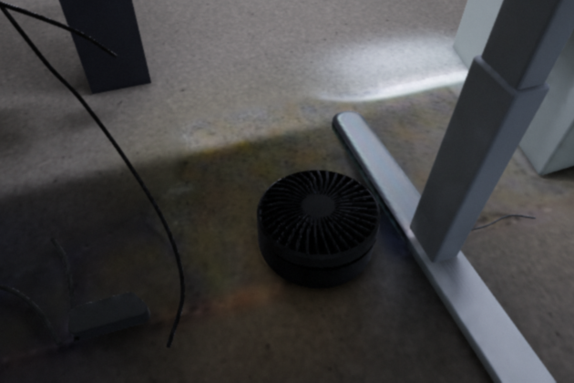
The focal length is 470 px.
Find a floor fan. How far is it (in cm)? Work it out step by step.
Position in the image: (292, 218)
Edges: (257, 229), (379, 229)
Apparent span = 379 - 257 = 122 px
Real span ~ 19.6 cm
Distance = focal length * real span / apparent span = 470 * 19.6 / 122 = 75.5 cm
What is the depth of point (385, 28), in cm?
131.6
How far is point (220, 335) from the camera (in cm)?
72.6
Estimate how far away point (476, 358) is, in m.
0.701
